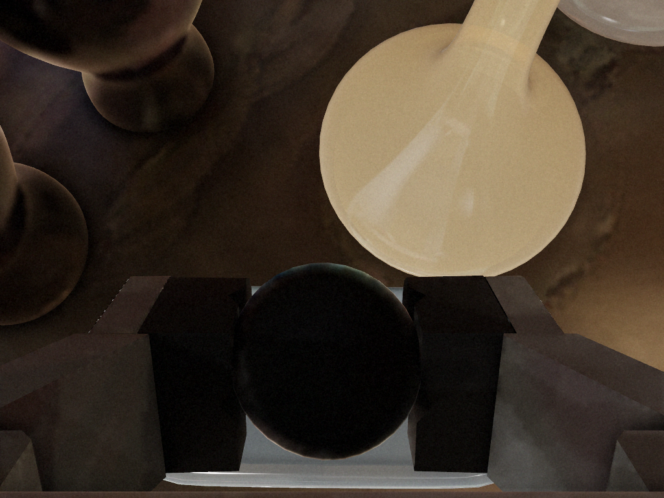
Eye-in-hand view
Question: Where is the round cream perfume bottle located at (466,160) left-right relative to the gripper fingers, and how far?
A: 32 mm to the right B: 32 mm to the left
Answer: A

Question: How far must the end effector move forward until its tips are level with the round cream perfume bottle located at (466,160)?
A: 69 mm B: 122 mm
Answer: A

